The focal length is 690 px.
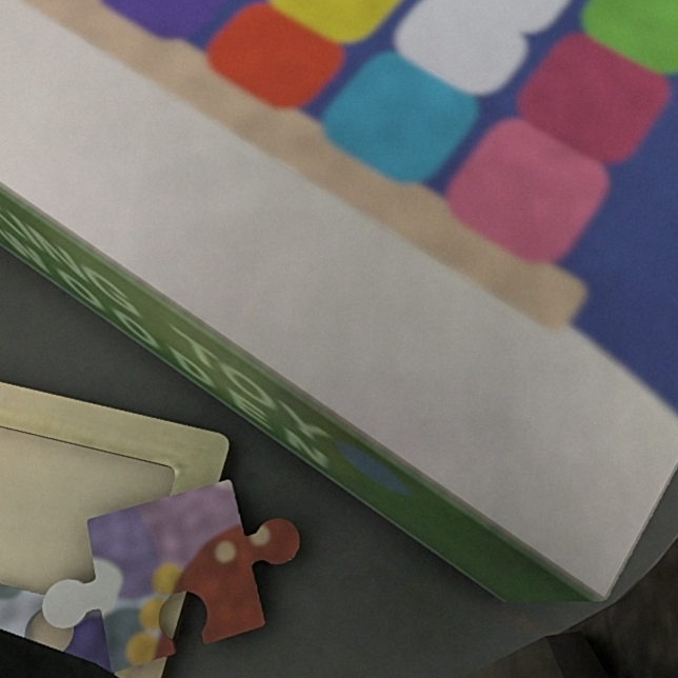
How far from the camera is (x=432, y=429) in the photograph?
0.097m

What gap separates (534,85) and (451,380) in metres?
0.056

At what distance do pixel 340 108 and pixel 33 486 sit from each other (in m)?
0.101

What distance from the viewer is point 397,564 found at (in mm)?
144

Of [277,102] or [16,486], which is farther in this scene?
[16,486]

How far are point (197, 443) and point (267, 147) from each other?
0.067m

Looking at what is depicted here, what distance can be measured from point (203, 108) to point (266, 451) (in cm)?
7.4

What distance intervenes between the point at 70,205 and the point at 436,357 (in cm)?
6.2

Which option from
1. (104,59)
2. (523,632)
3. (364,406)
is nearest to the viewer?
(364,406)

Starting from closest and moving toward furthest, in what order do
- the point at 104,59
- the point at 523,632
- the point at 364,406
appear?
the point at 364,406
the point at 104,59
the point at 523,632

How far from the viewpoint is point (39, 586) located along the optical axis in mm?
139

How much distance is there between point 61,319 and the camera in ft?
0.537

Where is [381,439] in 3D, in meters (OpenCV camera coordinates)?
(0.006, 0.014, 0.096)

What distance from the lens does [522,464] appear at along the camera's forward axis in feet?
0.312

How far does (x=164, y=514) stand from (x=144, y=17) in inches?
3.70

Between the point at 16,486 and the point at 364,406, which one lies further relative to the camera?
the point at 16,486

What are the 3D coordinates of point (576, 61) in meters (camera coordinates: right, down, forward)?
(0.041, -0.048, 0.120)

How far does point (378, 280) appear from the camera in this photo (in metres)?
0.105

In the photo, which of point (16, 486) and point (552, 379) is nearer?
point (552, 379)

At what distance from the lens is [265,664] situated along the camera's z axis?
0.137 m

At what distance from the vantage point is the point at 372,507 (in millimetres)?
146

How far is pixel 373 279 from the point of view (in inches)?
4.14

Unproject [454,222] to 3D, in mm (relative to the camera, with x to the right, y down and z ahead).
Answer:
(18, -18, 109)
